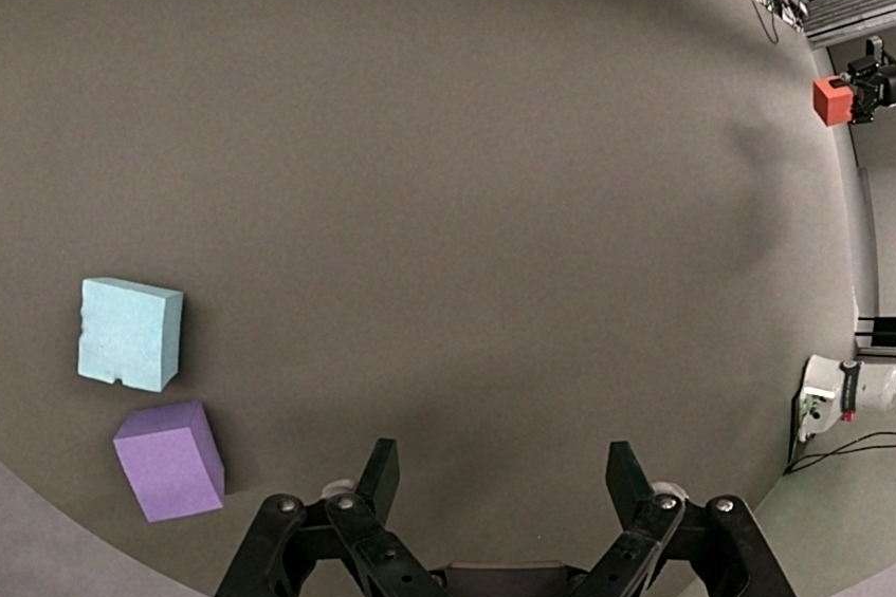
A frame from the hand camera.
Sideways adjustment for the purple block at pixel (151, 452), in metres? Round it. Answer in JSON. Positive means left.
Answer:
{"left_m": 0.21}
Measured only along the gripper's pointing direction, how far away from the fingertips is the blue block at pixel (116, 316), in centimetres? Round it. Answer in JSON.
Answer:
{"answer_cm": 2}
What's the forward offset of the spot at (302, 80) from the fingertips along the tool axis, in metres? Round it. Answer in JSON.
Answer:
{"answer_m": 0.17}
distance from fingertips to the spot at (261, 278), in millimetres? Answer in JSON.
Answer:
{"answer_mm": 221}
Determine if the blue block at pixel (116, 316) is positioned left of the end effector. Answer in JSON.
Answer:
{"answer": true}
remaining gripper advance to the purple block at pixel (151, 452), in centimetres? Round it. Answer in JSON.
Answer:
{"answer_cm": 1}
